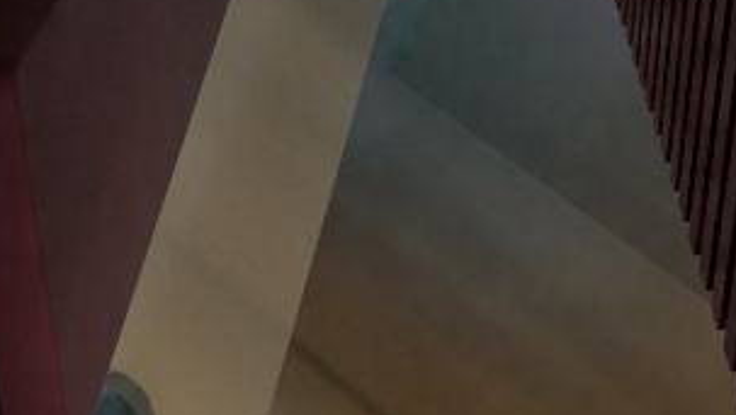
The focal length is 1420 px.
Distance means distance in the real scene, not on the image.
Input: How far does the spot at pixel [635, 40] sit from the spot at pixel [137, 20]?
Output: About 4.4 centimetres.
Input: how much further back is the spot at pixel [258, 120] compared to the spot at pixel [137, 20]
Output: About 21.1 centimetres.
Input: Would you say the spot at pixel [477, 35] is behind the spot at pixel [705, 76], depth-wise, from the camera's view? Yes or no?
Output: Yes.
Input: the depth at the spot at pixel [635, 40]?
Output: About 11.1 centimetres.
